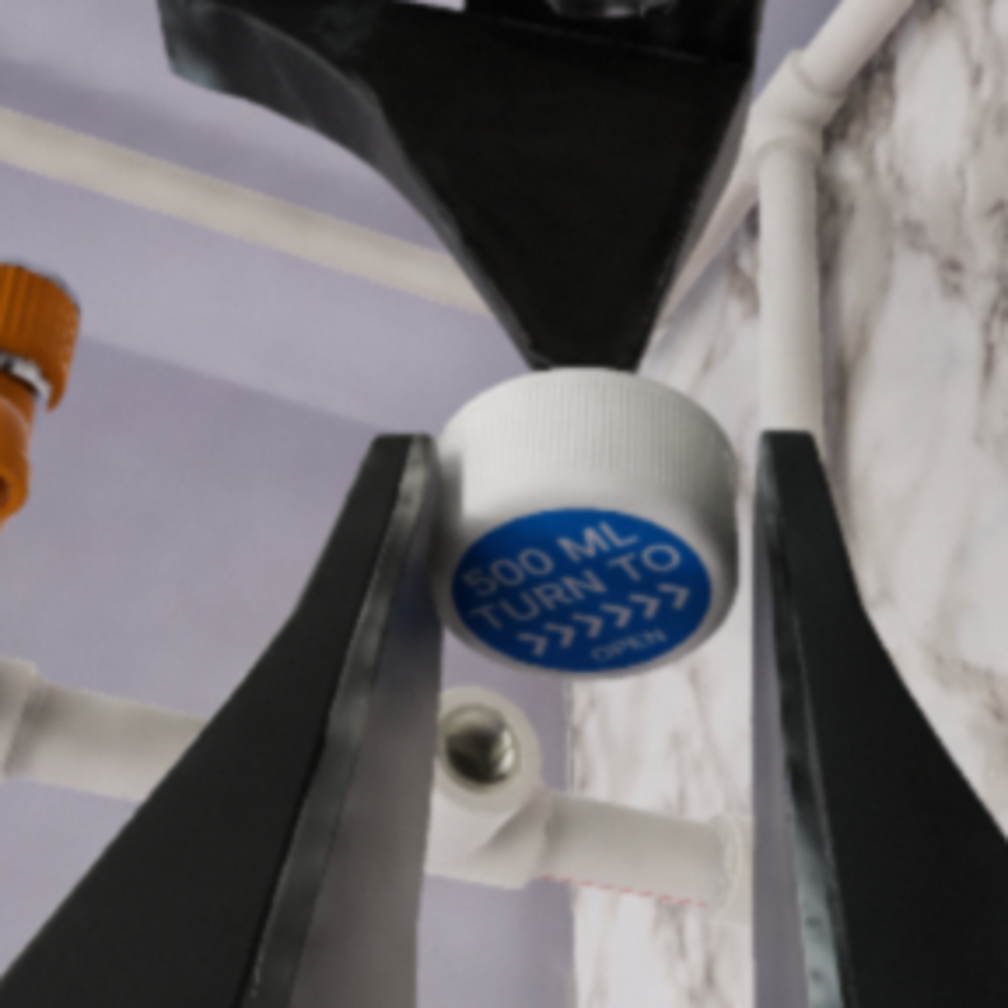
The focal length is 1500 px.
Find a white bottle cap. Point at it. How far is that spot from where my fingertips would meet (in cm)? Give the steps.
Where the fingertips would meet: at (590, 542), depth ≈ 15.1 cm
White bottle cap: at (544, 502), depth ≈ 13.3 cm
Forward = object depth - fingertip depth = 13.3 - 15.1 = -1.8 cm
Right of the fingertips ≈ -0.3 cm
Down from the fingertips ≈ -0.7 cm
Straight-line distance = √(forward² + right² + down²) = √((-1.8)² + (-0.3)² + (-0.7)²) = 2.0 cm
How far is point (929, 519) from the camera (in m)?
0.520
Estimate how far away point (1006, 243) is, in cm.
53.5
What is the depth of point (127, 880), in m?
0.100
